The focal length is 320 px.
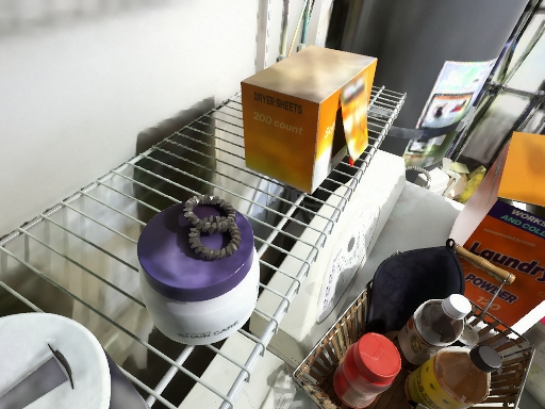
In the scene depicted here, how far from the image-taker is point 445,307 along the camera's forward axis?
44.7cm

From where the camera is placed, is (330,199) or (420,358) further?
(330,199)

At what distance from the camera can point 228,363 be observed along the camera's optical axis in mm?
487

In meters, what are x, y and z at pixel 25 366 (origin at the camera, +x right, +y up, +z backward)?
(-0.097, -0.064, -0.123)

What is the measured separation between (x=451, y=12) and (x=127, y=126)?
836 millimetres

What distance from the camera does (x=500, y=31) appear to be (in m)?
0.849

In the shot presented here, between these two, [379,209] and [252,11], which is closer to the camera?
[252,11]

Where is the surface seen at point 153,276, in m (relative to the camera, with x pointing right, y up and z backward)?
(-0.082, -0.050, -0.219)

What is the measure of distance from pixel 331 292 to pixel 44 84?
52.8 centimetres

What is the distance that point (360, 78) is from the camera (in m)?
0.408

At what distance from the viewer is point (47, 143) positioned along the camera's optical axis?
37.1 cm

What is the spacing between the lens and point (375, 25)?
3.061ft

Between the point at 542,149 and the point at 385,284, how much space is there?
41.4cm

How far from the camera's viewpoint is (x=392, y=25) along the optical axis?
2.909ft

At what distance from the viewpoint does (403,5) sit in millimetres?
844

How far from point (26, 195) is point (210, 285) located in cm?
29.8

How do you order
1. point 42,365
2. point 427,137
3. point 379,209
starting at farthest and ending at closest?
point 427,137, point 379,209, point 42,365
